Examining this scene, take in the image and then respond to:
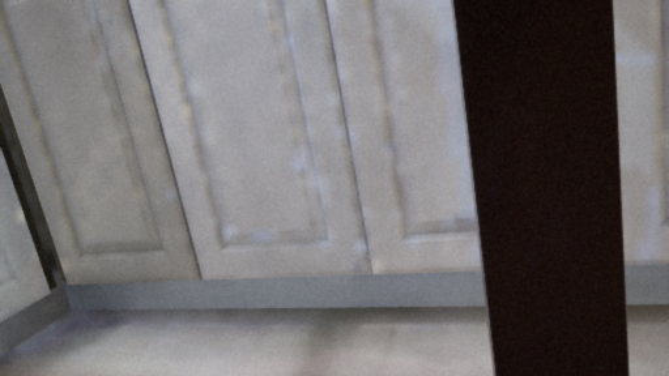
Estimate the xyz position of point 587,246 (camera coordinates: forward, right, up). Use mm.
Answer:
(357, 187, -43)

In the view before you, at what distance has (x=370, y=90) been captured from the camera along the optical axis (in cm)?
68.1

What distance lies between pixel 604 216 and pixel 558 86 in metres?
0.100

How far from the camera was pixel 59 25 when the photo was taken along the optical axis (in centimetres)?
80.6

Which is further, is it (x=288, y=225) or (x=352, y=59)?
(x=288, y=225)

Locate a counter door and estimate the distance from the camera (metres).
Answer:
(102, 156), 0.855 metres

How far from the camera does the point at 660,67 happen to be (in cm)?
57.7

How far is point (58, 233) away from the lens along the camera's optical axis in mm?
941

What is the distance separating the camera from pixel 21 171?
1.603 meters

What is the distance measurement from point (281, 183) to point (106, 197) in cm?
35.1

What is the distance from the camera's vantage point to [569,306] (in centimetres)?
37.1

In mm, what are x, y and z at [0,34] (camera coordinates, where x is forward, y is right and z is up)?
(848, -586, 270)

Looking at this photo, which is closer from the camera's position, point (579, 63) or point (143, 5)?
point (579, 63)

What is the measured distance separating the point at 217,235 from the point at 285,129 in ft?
0.766

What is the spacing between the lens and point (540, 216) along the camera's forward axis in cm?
35.8

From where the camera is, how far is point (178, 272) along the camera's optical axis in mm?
878

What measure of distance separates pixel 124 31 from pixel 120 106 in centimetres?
12.4

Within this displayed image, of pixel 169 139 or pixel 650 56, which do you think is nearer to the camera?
pixel 650 56
